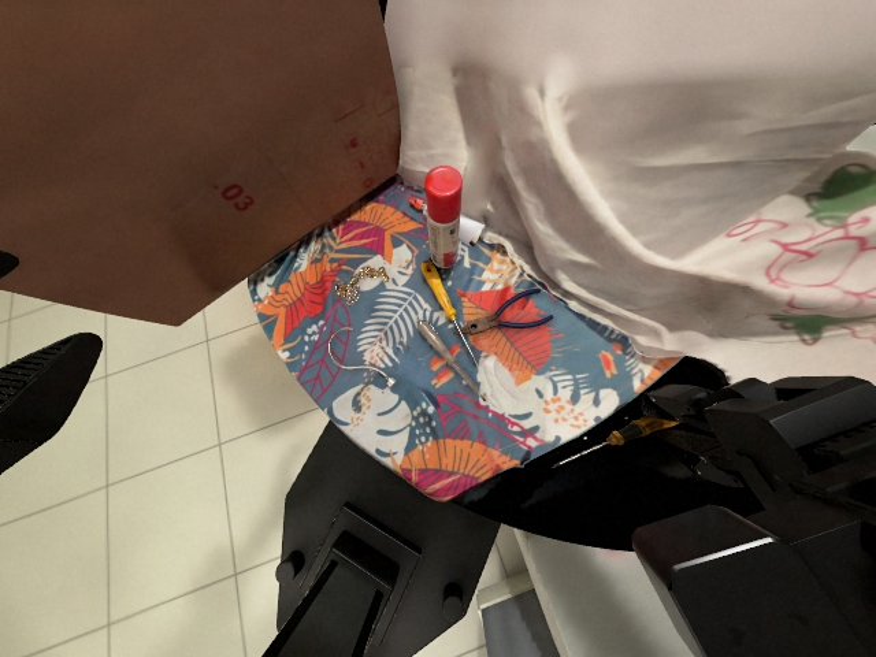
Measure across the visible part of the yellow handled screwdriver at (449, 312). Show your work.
True size ~ 16.1 cm
Edges: (424, 261), (477, 366)
Size in pixels = sqrt((477 - 424)**2 + (366 - 261)**2) = 118 px
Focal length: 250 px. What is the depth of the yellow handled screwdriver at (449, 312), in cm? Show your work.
Depth = focal length * true size / size in pixels = 250 * 16.1 / 118 = 34.1 cm
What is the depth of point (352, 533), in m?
0.68
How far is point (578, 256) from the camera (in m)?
0.30
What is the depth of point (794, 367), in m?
0.30
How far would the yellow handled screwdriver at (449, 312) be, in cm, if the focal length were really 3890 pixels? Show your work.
Depth = focal length * true size / size in pixels = 3890 * 16.1 / 118 = 530.8 cm
